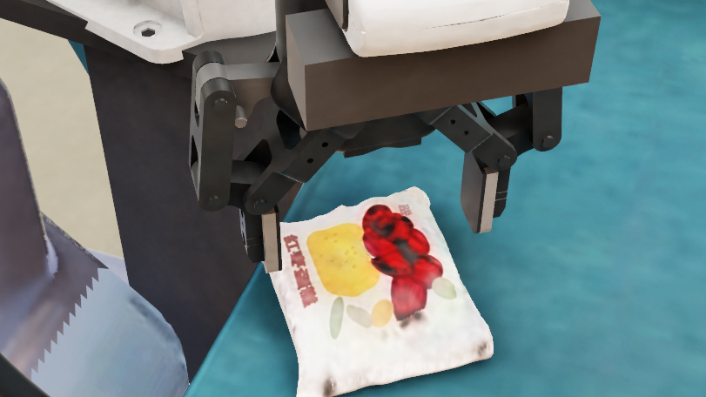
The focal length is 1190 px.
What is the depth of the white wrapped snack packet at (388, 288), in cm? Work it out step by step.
Physical span: about 8.0 cm
Endpoints: (285, 318), (456, 269)
Apparent span = sqrt((456 - 285)^2 + (318 - 269)^2) = 178 px
Depth = focal length * physical span / apparent span = 1190 * 8.0 / 178 = 53.5 cm
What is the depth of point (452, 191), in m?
0.606
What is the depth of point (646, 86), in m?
0.660
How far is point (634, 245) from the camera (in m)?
0.577
